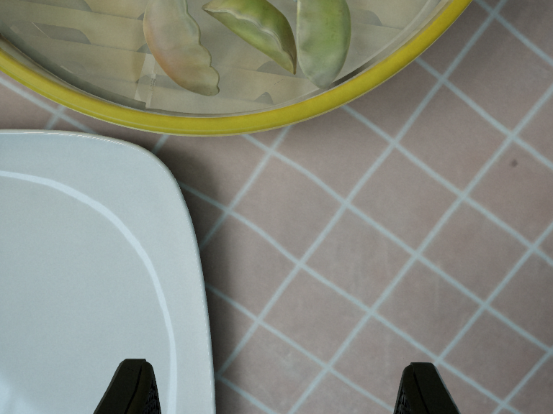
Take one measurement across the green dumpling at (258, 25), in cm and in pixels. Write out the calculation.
Actual size ≈ 1.8 cm
Opposite edges: (247, 42), (273, 5)
Apparent size = √((273 - 247)² + (42 - 5)²) = 45 px
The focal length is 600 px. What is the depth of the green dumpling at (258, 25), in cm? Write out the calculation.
Distance from the camera = focal length · actual size / apparent size = 600 · 1.8 / 45 = 24.0 cm
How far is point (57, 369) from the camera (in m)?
0.315
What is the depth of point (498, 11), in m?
0.291
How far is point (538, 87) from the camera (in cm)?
30.0
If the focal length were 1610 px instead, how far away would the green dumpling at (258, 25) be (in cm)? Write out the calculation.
Distance from the camera = focal length · actual size / apparent size = 1610 · 1.8 / 45 = 64.4 cm
